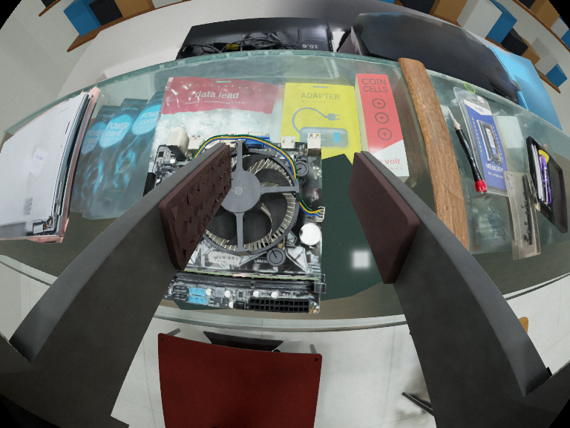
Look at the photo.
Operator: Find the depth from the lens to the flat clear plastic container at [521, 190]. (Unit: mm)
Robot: 218 millimeters
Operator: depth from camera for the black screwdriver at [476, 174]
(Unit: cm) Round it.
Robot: 22 centimeters
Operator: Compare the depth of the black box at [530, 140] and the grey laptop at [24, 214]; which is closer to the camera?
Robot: the grey laptop
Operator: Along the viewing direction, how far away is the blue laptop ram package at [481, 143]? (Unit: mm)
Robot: 239 millimeters
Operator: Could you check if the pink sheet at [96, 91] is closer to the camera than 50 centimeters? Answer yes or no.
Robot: yes
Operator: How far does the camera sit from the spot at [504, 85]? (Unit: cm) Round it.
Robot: 31 centimeters
